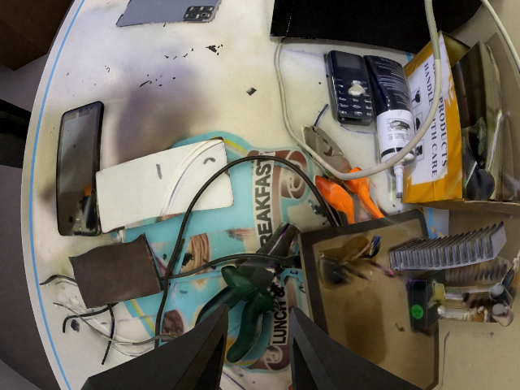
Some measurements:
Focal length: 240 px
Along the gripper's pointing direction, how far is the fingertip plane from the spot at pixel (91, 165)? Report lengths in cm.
Roughly 14.0 centimeters
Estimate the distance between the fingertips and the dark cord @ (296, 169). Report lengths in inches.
Roughly 6.2 inches
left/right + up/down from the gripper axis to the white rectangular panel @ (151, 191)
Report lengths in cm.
Left 11.5 centimeters; up 3.0 centimeters
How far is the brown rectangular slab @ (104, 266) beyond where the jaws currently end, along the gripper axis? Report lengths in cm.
Roughly 10.4 centimeters
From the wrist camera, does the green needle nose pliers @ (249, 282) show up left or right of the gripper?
Left
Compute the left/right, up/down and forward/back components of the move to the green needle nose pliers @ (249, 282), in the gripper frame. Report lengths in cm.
Left 1.2 centimeters; down 5.1 centimeters; forward 10.4 centimeters
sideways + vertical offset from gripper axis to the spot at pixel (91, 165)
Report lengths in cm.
Left 20.1 centimeters; up 6.1 centimeters
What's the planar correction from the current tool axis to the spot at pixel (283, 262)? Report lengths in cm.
Right 1.9 centimeters; down 2.6 centimeters
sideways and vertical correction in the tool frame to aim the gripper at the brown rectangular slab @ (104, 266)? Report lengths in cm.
Left 17.7 centimeters; down 5.0 centimeters
